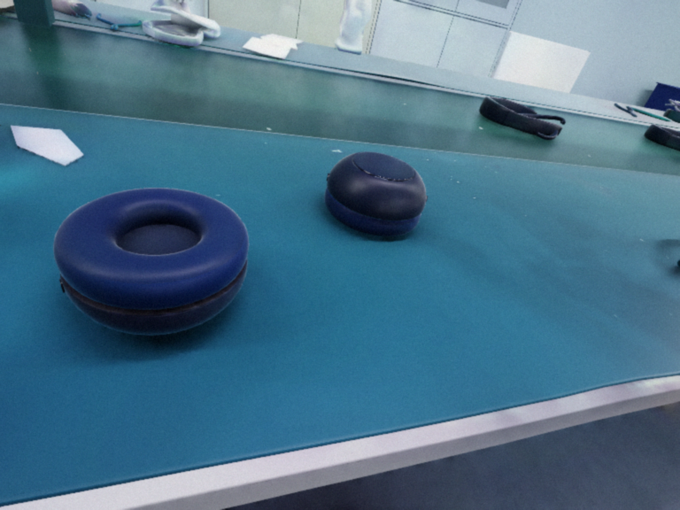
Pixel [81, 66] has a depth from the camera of 487 mm.
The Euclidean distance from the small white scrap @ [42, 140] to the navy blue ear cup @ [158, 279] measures 246 mm.
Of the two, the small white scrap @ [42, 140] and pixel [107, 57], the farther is pixel [107, 57].
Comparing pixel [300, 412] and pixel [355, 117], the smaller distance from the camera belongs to pixel [300, 412].
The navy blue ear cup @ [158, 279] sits 145 mm from the camera.
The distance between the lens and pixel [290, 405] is 161 mm.
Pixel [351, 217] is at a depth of 276 mm.
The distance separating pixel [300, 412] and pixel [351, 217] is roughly 152 mm.
